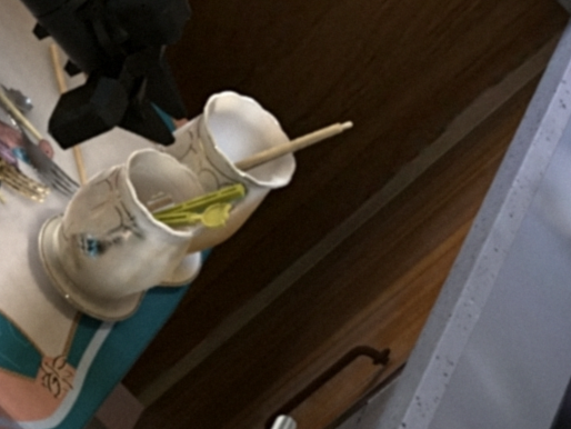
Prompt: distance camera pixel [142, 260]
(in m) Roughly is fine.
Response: roughly 3.2m

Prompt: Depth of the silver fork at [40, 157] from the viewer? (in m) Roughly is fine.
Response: roughly 3.3m

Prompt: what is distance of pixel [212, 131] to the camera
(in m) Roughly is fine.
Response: roughly 3.3m

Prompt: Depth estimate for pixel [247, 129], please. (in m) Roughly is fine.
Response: roughly 3.3m

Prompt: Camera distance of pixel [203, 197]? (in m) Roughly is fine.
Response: roughly 3.2m

